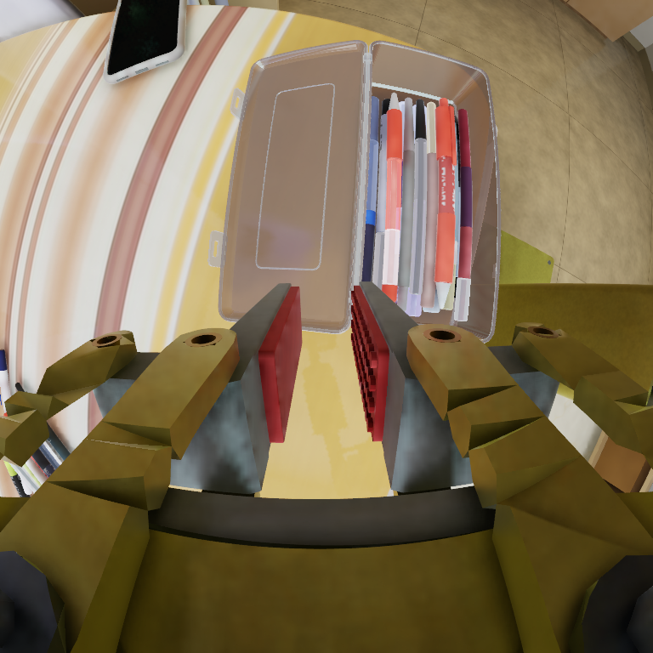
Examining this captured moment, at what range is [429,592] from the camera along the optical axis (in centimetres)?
1.5

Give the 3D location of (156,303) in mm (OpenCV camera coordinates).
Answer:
(-114, -16, 193)

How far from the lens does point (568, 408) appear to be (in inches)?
43.11

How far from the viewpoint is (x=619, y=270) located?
1055 mm

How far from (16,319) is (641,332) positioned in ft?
1.869

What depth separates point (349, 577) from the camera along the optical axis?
1.7 centimetres

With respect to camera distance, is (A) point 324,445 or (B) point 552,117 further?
(B) point 552,117

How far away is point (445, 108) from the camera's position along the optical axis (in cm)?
16.4

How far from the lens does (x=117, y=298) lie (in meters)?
0.190

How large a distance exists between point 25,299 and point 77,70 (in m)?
0.215

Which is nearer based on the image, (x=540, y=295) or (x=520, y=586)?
(x=520, y=586)

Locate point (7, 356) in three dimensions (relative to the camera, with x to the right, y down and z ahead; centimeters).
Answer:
(-28.8, 2.7, 18.2)

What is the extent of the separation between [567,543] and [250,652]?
0.066 feet

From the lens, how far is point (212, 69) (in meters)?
0.175

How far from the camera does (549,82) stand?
0.926 metres

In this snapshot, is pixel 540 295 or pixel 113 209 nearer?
pixel 113 209

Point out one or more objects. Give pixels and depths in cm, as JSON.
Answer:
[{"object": "wine red pen", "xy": [466, 241], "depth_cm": 18.3}, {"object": "red click pen", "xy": [444, 127], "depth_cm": 16.6}, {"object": "black phone", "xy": [132, 45], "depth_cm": 15.4}, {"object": "pinkish beige pen", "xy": [429, 291], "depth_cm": 18.6}, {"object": "grey pen", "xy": [409, 194], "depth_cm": 18.0}]

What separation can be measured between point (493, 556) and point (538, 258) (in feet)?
2.963
